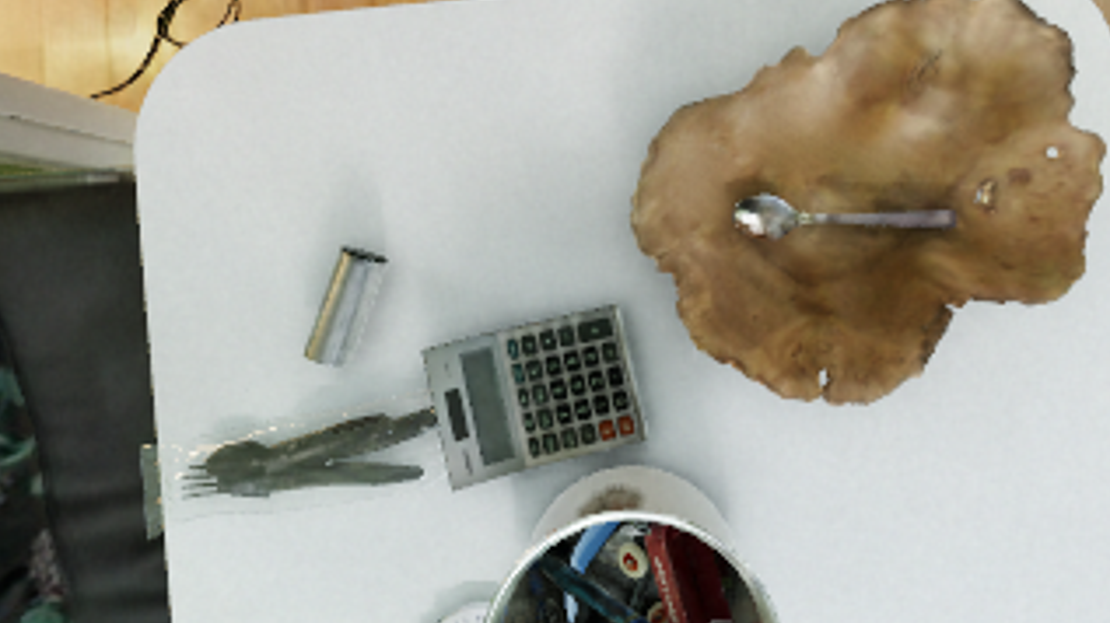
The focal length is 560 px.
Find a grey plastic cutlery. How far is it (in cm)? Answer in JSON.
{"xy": [278, 453], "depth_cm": 40.0}
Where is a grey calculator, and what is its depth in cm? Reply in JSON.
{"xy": [540, 407], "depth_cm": 40.2}
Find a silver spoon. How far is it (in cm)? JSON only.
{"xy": [772, 211], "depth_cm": 40.6}
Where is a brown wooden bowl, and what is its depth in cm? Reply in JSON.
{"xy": [992, 113], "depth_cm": 37.7}
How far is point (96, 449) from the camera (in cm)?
62.7
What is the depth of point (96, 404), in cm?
62.9
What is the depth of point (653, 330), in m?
0.419
